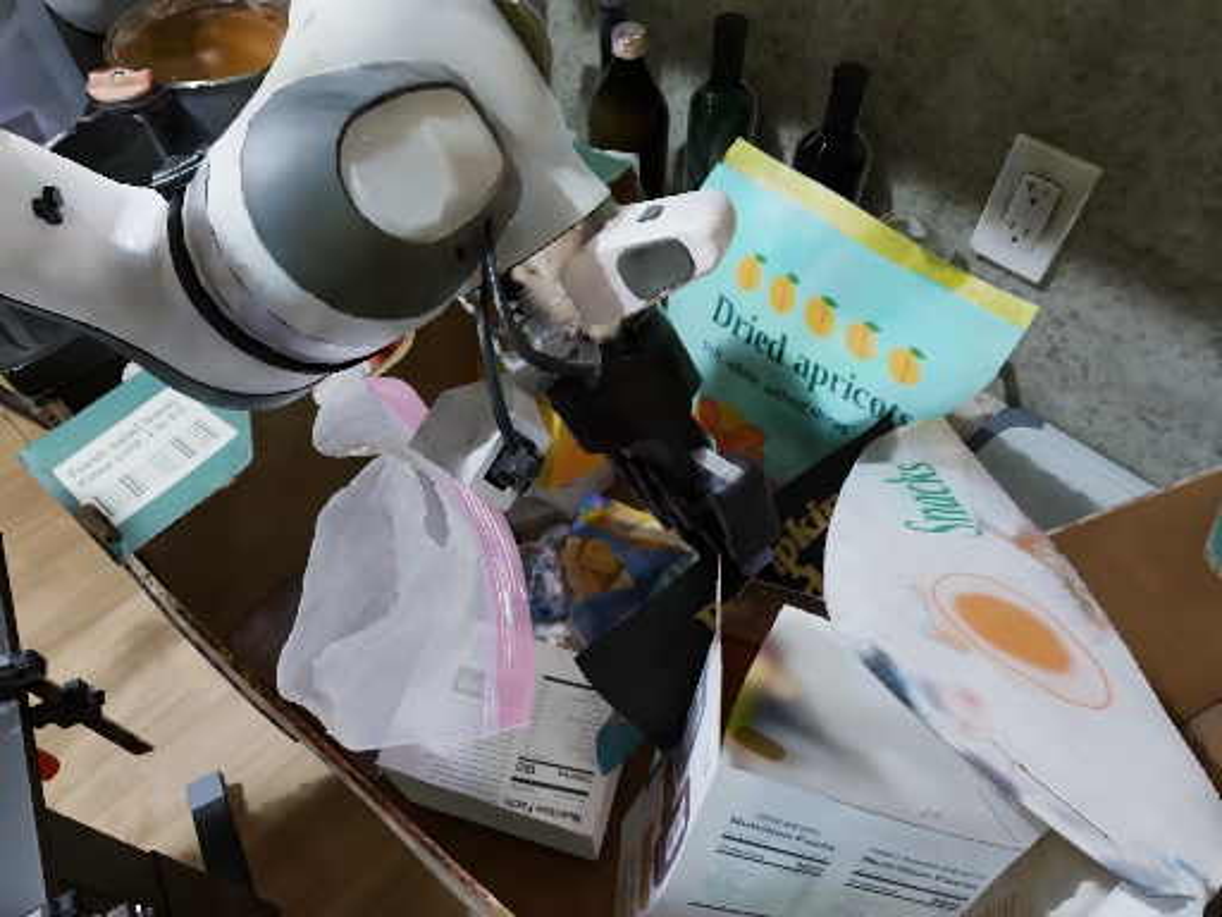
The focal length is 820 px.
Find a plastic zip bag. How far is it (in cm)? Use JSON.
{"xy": [414, 617], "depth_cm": 45.7}
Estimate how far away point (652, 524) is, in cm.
61.7
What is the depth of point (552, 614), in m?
0.64
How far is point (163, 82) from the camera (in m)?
0.83
